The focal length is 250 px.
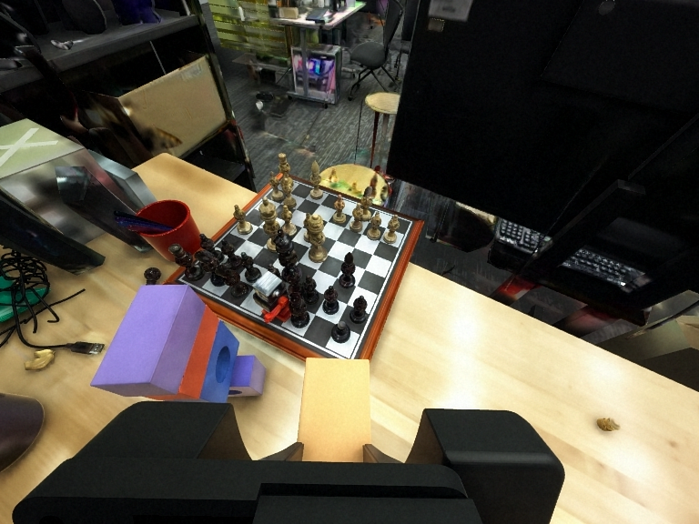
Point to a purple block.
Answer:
(134,368)

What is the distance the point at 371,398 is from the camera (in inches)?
14.34

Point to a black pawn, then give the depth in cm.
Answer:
(254, 277), 43.4 cm

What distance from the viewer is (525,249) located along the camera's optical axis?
88.2 cm

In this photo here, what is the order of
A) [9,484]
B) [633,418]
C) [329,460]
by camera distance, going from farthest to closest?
[633,418], [9,484], [329,460]

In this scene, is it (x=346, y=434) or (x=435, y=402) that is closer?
(x=346, y=434)

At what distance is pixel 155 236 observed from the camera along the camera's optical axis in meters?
0.406

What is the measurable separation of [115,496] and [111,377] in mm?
188

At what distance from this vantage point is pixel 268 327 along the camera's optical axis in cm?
39.5

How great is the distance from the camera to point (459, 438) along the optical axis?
4.2 cm

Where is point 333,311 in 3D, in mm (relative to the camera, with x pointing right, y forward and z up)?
(-26, 407, -81)

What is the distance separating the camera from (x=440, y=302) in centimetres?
46.3

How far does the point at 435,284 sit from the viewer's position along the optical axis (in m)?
0.485

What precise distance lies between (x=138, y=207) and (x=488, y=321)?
738 millimetres

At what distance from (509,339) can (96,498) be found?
0.512 meters

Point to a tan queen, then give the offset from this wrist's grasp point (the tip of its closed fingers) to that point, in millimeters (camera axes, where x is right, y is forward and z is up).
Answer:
(315,239), offset (-50, 296, 140)

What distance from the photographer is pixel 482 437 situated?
43mm

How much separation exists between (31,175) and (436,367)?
0.692 metres

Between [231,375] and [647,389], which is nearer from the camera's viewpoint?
[231,375]

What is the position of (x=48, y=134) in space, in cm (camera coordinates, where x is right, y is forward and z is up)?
(-51.3, 42.7, 21.8)
